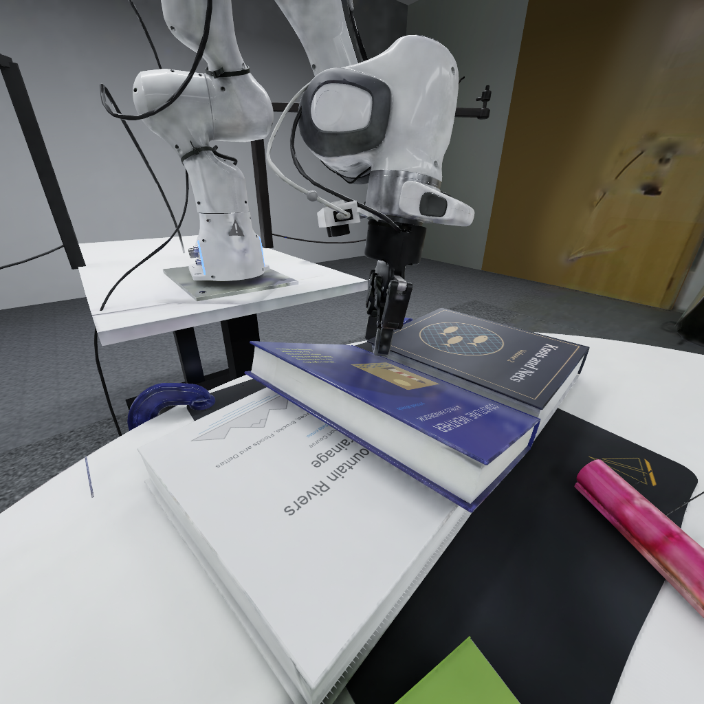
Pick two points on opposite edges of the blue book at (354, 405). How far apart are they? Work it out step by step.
True size ≈ 26.6 cm
Edges: (252, 365), (512, 468)
Size in pixels = √((512 − 252)² + (468 − 365)²) = 280 px
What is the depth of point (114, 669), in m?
0.198
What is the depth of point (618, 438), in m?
0.379
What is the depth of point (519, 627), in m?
0.217
